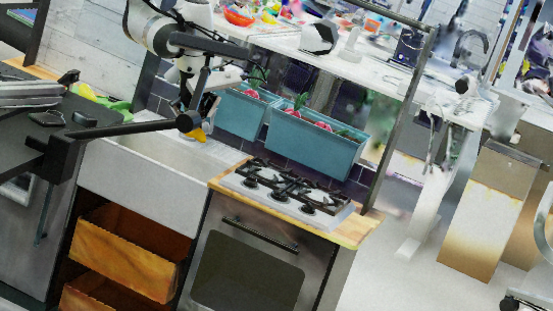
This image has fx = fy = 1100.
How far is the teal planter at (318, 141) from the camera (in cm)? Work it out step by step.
Actual size: about 25.1 cm
Endpoints: (270, 121), (359, 159)
Size in the image = sqrt((359 - 270)^2 + (159 - 121)^2) = 97 px
Depth = focal length * actual size / size in the image = 1100 * 25.1 / 97 = 284.6 cm
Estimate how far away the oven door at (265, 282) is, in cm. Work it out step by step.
Actual size: about 33.1 cm
Endpoints: (195, 252), (314, 304)
Size in the image = sqrt((314 - 195)^2 + (304 - 252)^2) = 130 px
Depth = focal length * actual size / size in the image = 1100 * 33.1 / 130 = 280.1 cm
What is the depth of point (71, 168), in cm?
220.5
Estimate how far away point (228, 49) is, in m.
2.328
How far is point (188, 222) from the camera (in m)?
2.724
